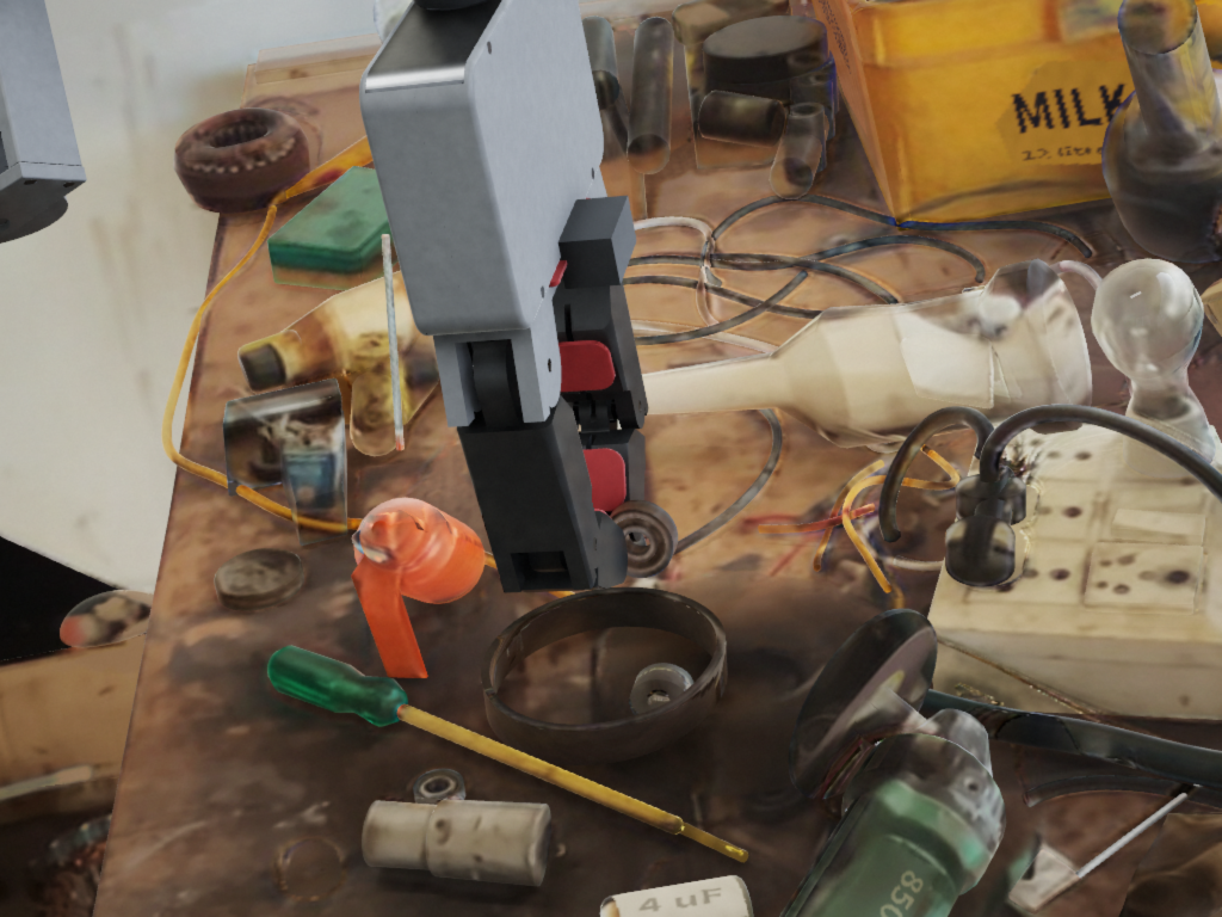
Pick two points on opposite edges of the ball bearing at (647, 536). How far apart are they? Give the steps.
Physical span ≈ 3.5 cm
Edge pixels: (637, 500), (657, 572)
Span in the image = sqrt((657 - 637)^2 + (572 - 500)^2) = 75 px
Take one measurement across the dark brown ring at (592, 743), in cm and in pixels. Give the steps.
Physical span ≈ 11.7 cm
Edge pixels: (483, 692), (726, 659)
Span in the image = sqrt((726 - 483)^2 + (692 - 659)^2) = 245 px
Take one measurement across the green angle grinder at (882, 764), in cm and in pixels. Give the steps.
Physical span ≈ 8.9 cm
Edge pixels: (787, 759), (991, 770)
Span in the image = sqrt((991 - 787)^2 + (770 - 759)^2) = 204 px
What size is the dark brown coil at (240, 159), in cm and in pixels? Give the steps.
Physical span ≈ 10.0 cm
Edge pixels: (177, 176), (308, 143)
Span in the image = sqrt((308 - 177)^2 + (176 - 143)^2) = 135 px
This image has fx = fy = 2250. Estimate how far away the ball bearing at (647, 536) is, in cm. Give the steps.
Depth = focal length * physical span / span in the image = 2250 * 3.5 / 75 = 105.0 cm
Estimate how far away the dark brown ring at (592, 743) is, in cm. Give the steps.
Depth = focal length * physical span / span in the image = 2250 * 11.7 / 245 = 107.4 cm
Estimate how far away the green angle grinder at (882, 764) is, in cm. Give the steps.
Depth = focal length * physical span / span in the image = 2250 * 8.9 / 204 = 98.2 cm
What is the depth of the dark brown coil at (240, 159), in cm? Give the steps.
Depth = focal length * physical span / span in the image = 2250 * 10.0 / 135 = 166.7 cm
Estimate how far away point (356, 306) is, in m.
1.408
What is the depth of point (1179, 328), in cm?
103.8
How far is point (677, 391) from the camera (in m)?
1.253
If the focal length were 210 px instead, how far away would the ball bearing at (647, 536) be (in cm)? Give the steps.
Depth = focal length * physical span / span in the image = 210 * 3.5 / 75 = 9.8 cm
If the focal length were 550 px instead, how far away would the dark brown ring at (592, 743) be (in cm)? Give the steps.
Depth = focal length * physical span / span in the image = 550 * 11.7 / 245 = 26.3 cm
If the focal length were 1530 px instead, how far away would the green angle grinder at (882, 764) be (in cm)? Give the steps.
Depth = focal length * physical span / span in the image = 1530 * 8.9 / 204 = 66.8 cm
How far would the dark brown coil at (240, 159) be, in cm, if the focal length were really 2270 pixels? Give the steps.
Depth = focal length * physical span / span in the image = 2270 * 10.0 / 135 = 168.1 cm
